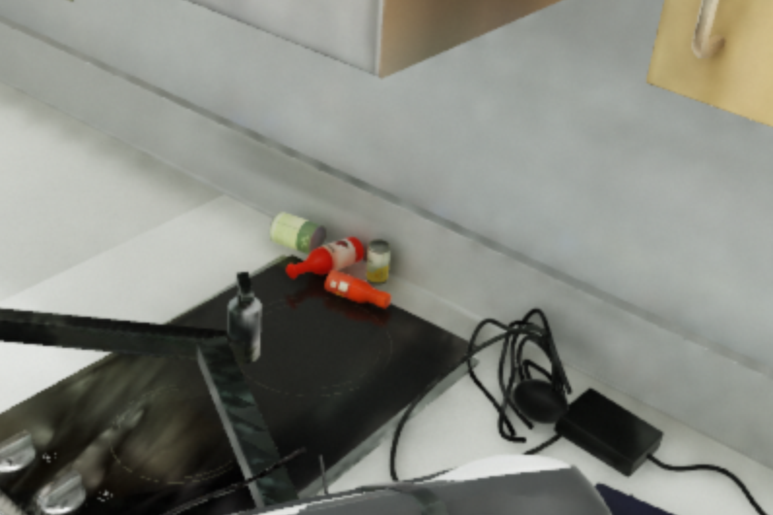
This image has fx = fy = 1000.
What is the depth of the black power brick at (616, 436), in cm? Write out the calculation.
True size ≈ 9.4 cm
Endpoints: (569, 407), (646, 455)
Size in pixels = sqrt((646 - 569)^2 + (455 - 407)^2) = 91 px
Distance from the camera = focal length * true size / size in pixels = 1000 * 9.4 / 91 = 103.3 cm
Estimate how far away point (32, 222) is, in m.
1.277
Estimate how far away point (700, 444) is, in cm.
107.0
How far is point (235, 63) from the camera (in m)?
1.289
